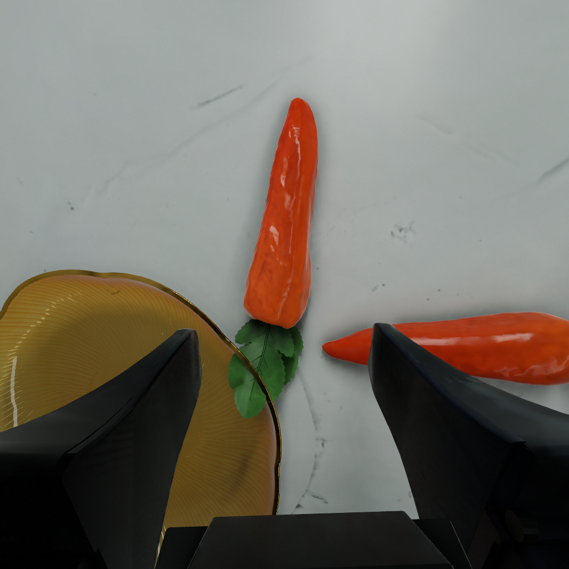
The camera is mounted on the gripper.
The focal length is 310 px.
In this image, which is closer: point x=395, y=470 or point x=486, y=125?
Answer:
point x=486, y=125
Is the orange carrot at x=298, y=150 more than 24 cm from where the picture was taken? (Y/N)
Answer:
N
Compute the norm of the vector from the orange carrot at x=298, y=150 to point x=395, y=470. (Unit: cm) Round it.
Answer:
23
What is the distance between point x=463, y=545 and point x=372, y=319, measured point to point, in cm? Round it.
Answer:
15
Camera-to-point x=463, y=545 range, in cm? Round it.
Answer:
6
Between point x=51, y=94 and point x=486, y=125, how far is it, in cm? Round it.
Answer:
30
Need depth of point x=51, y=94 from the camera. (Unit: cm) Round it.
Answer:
23
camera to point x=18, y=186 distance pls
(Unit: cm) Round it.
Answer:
25
